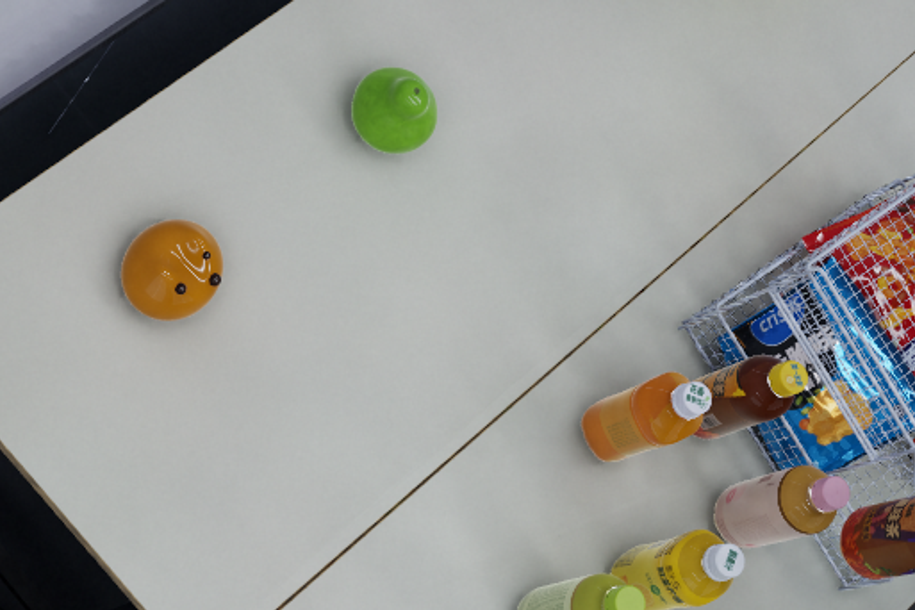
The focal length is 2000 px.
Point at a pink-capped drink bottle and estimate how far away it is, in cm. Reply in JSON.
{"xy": [776, 498], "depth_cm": 174.6}
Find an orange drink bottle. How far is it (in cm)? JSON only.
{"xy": [612, 439], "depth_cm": 176.4}
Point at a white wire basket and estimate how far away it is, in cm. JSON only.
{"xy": [873, 457], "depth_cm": 175.0}
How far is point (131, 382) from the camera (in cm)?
164.5
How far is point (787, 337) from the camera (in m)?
1.83
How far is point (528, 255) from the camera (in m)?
1.82
